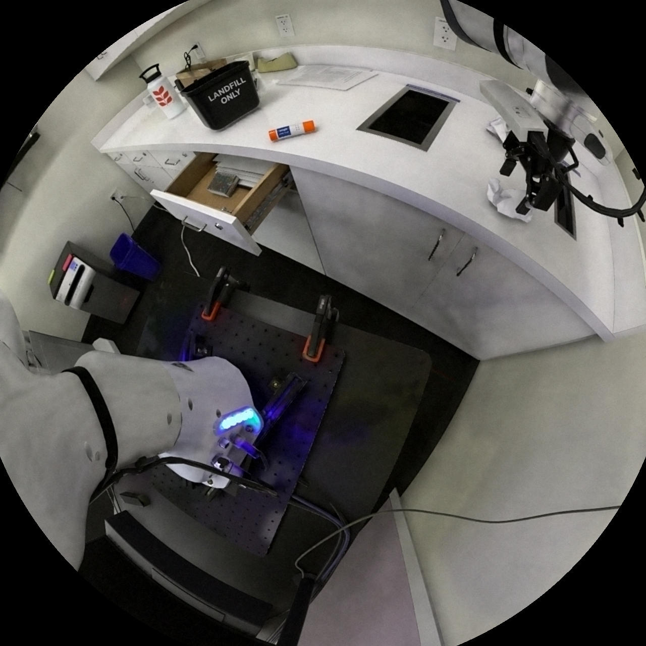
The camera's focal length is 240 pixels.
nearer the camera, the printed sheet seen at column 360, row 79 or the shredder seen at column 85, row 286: The printed sheet.
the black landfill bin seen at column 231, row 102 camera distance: 42cm.
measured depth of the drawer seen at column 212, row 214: 47cm.
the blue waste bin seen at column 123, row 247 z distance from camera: 123cm.
